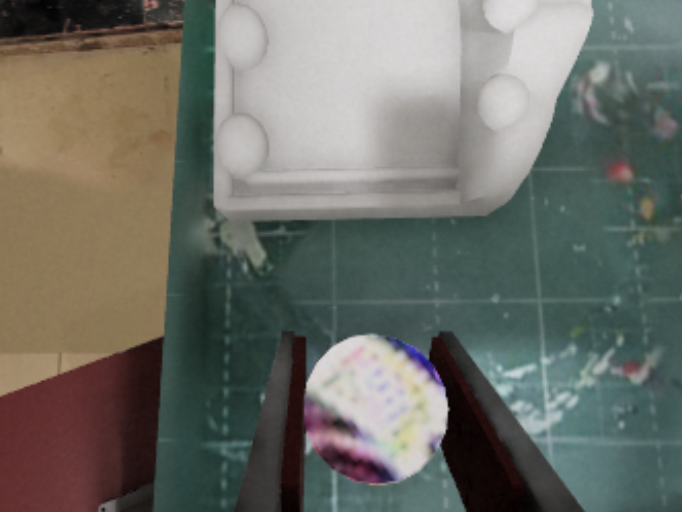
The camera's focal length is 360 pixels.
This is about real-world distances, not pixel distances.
Next, the distance between the point at (231, 159) and the point at (372, 93).
Around 0.056 meters

How far does the point at (83, 478) lie from the point of view of this shot?
Around 0.487 meters

The point at (372, 93) — depth?
Around 0.133 meters

